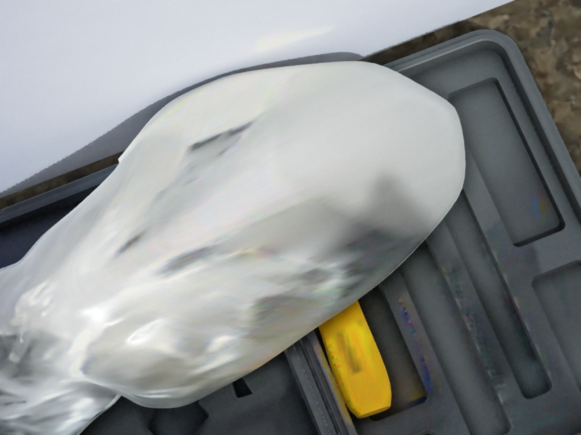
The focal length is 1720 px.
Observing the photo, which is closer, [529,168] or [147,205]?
[147,205]

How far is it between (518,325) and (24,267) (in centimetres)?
22.0

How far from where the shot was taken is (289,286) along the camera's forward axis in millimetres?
734

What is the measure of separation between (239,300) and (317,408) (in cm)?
6.1

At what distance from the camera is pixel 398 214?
0.756 m

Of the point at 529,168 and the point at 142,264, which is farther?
the point at 529,168

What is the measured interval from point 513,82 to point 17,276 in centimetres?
24.7

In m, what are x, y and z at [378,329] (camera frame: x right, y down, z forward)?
(0.039, 0.050, 0.769)

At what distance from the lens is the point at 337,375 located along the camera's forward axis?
2.459 ft

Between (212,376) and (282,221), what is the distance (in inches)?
2.84

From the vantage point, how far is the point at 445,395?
754mm

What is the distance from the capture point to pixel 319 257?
74.0cm

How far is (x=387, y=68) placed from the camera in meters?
0.779

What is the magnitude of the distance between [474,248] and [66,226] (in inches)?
7.32

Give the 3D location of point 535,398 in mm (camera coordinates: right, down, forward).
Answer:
(107, 79, 753)

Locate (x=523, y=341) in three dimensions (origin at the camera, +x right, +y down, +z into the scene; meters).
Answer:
(0.103, 0.055, 0.766)

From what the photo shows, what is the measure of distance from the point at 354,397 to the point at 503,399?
0.216 feet

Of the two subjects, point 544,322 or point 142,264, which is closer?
point 142,264

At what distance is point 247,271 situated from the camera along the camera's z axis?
72.6 centimetres

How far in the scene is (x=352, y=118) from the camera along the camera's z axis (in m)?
0.763

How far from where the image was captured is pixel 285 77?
0.766m
